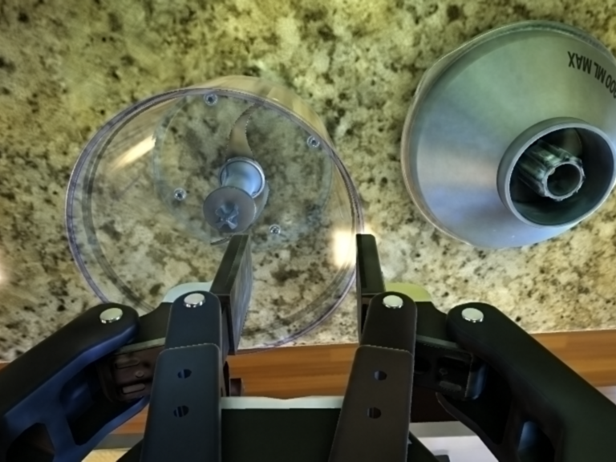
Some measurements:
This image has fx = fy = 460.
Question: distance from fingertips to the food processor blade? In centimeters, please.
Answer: 11.7

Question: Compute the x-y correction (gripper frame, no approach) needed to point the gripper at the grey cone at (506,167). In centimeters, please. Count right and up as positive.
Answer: [9.5, 0.8]

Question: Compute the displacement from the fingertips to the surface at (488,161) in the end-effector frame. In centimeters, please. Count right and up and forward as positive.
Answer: [9.0, 0.7, 8.9]

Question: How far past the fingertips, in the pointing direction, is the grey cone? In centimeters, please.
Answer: 7.6

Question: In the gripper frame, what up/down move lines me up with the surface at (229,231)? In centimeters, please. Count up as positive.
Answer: -2.9

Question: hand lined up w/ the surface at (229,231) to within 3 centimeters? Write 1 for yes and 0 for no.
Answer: 0

